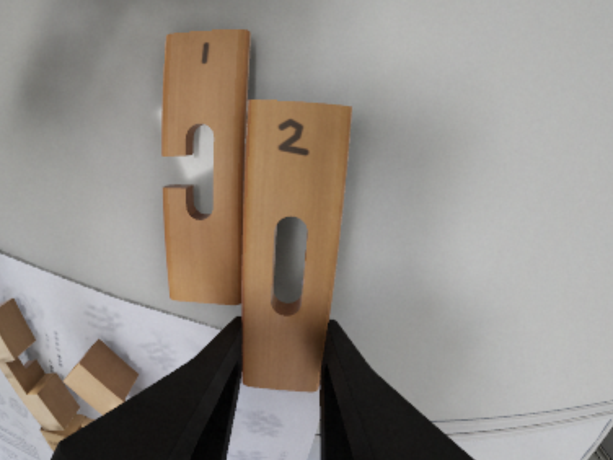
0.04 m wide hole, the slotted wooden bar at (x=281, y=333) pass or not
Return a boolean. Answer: True
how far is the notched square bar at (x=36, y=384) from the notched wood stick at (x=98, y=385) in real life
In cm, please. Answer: ~5.6 cm
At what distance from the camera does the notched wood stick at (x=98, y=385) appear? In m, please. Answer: ~0.118 m
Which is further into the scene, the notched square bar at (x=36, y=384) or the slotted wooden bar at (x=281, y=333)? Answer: The notched square bar
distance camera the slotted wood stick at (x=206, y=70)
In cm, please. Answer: ~9.1 cm
